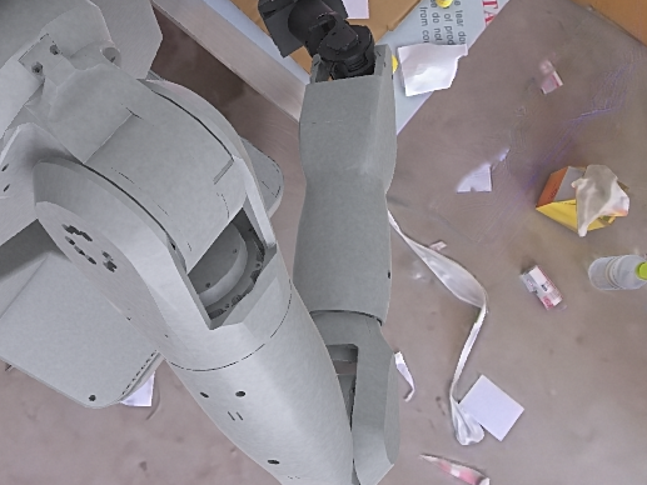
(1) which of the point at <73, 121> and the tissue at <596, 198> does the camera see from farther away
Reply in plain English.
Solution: Measured from the camera, the farther of the point at <73, 121> and the tissue at <596, 198> is the tissue at <596, 198>.
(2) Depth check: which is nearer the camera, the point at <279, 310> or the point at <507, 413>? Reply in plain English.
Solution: The point at <279, 310> and the point at <507, 413> differ in depth, and the closer of them is the point at <279, 310>.
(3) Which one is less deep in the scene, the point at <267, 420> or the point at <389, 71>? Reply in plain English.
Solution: Of the point at <267, 420> and the point at <389, 71>, the camera is closer to the point at <267, 420>.
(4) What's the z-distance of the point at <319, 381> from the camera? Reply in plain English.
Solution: In camera coordinates, the point at <319, 381> has a depth of 774 mm.
